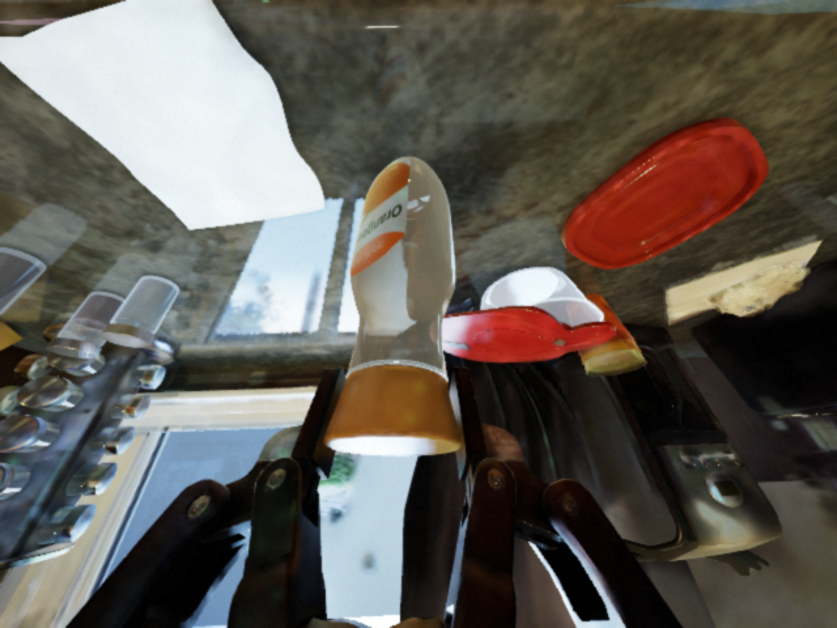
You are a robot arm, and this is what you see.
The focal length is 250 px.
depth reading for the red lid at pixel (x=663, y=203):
0.27 m
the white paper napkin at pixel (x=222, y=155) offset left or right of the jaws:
left: 0.16 m
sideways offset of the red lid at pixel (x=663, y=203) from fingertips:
right: 0.27 m
